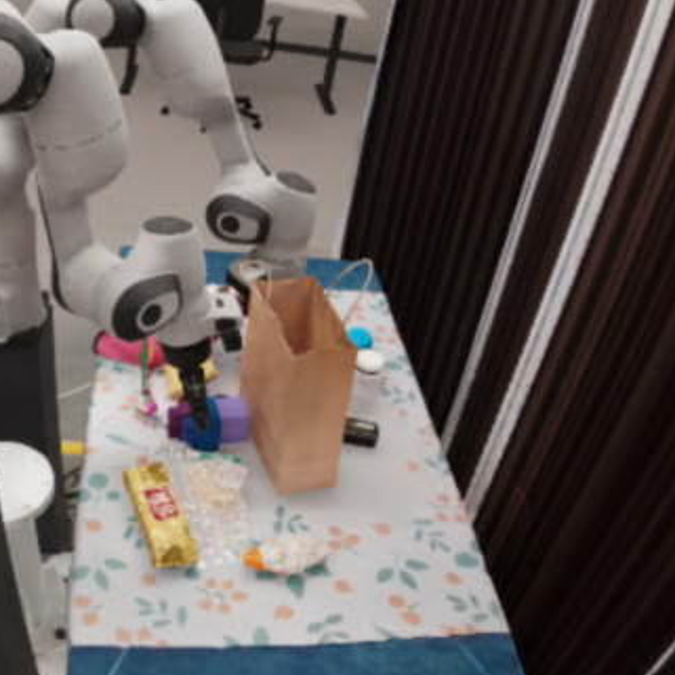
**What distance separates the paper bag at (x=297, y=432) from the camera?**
1.118 m

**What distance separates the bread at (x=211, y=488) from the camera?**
1.087 m

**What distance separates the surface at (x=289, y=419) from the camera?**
1.091 m

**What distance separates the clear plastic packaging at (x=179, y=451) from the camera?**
1.157 m

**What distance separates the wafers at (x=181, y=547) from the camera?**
0.994 m

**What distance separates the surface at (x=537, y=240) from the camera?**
1.525 m

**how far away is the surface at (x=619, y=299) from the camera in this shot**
1.130 m

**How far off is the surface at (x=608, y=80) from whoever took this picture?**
1.184 m

